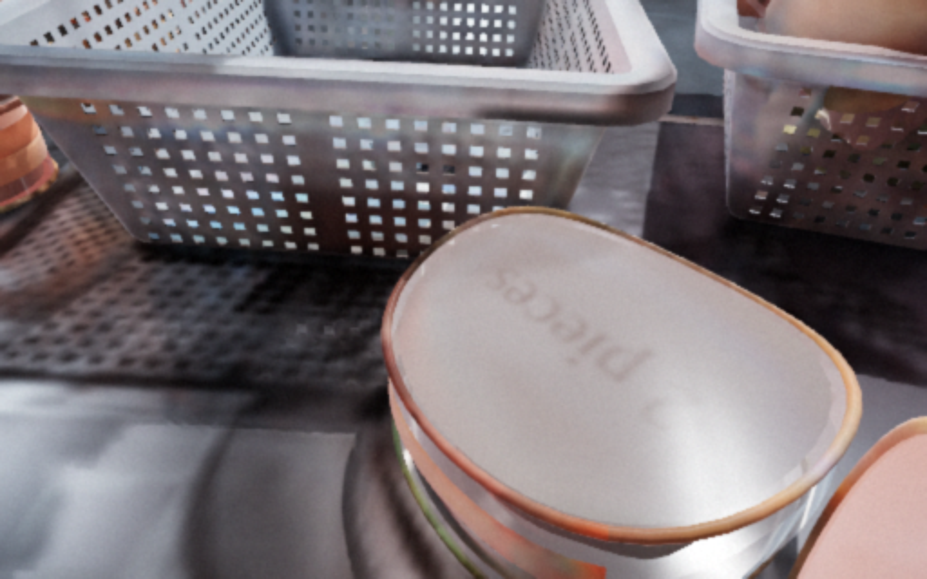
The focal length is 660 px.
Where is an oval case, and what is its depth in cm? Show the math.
Position in the image: (558, 433)
Endpoints: (389, 392), (861, 392)
Size in pixels = 861 − 389 = 472 px
True size ≈ 14.8 cm
Depth = focal length × true size / size in pixels = 660 × 14.8 / 472 = 20.7 cm
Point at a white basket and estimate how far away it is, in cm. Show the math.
Position in the image: (263, 152)
Endpoints: (45, 130), (604, 130)
Size in pixels = 604 − 45 = 559 px
True size ≈ 25.4 cm
Depth = focal length × true size / size in pixels = 660 × 25.4 / 559 = 30.0 cm
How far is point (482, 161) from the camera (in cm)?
30.3
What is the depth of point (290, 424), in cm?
27.3
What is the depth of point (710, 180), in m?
0.454
